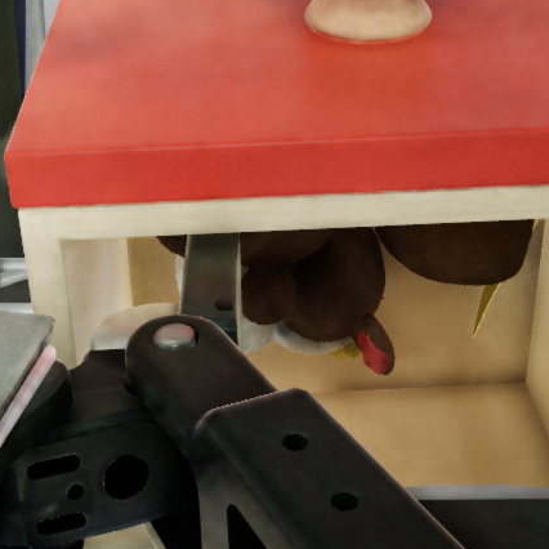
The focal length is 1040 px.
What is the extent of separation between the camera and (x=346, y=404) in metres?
0.278

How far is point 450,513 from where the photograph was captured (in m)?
0.099

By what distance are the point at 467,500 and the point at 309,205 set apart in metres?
0.058

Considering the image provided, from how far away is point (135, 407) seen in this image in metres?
0.120

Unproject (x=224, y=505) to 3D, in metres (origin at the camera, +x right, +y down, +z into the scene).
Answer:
(-0.005, 0.022, 0.102)

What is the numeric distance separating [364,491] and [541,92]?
84mm

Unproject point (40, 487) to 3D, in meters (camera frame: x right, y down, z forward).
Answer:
(-0.026, 0.024, 0.118)

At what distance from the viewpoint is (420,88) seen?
15.7cm

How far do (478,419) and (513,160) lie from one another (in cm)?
13.7

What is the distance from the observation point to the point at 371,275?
226 millimetres

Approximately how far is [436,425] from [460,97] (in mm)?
134

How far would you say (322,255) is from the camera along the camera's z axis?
226 millimetres

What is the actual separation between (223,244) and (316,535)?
0.071m

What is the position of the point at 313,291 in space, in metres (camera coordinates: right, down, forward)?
(0.008, 0.003, 0.224)

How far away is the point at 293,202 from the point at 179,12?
5.8 cm

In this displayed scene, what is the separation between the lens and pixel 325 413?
4.01 inches

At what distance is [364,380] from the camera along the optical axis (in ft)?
0.920

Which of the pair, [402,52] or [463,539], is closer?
[463,539]

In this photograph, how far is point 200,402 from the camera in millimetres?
110
